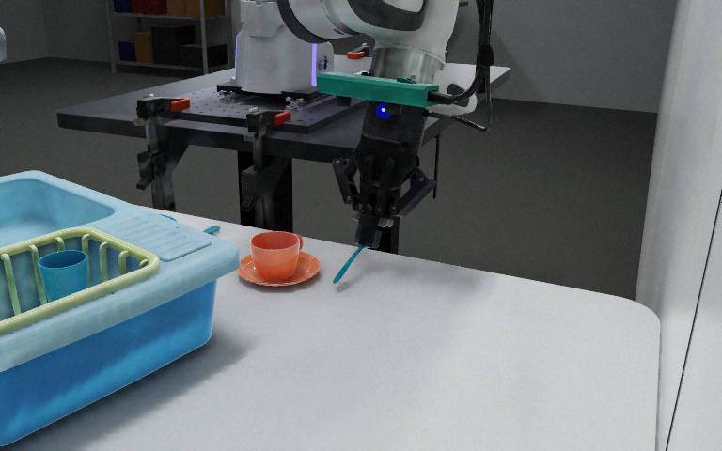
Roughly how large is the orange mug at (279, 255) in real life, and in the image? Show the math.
Physical size ~ 5.2 cm
Endpoints: (251, 255), (298, 255)
Apparent size = 298 - 251 = 47 px
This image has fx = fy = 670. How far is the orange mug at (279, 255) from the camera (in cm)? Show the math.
Depth = focal length * physical size / apparent size = 670 * 5.2 / 47 = 74.1 cm
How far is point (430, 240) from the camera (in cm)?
261.4
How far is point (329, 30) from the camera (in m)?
0.773
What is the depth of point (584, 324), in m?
0.705
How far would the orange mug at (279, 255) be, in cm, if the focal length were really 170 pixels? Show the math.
Depth = focal length * physical size / apparent size = 170 * 5.2 / 47 = 18.8 cm
